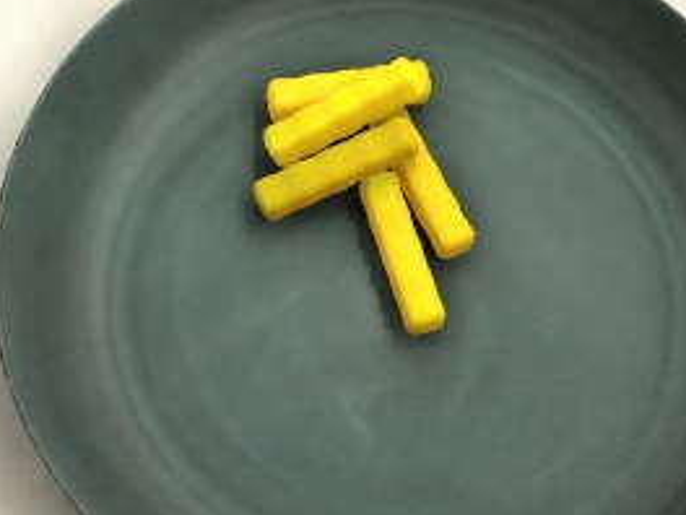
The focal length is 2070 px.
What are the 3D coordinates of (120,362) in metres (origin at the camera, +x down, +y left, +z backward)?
(0.033, 0.069, -0.643)

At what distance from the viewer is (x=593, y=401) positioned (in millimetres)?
645

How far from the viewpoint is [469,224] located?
65.5 cm

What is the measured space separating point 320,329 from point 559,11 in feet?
0.449

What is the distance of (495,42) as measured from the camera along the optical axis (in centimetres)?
69.3

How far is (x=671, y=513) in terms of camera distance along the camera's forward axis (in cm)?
62.3

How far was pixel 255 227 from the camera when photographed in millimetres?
664

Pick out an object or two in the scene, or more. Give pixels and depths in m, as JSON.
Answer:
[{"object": "yellow toy fry", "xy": [391, 232], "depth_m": 0.652}]

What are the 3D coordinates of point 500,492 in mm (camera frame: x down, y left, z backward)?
(71, -48, -632)

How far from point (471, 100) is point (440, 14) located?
3.2 cm

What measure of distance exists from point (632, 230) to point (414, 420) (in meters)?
0.098

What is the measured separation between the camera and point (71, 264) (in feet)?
2.135

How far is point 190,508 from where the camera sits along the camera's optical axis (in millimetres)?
624

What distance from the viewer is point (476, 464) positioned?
0.635 m

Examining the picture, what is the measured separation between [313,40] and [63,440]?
16.4cm
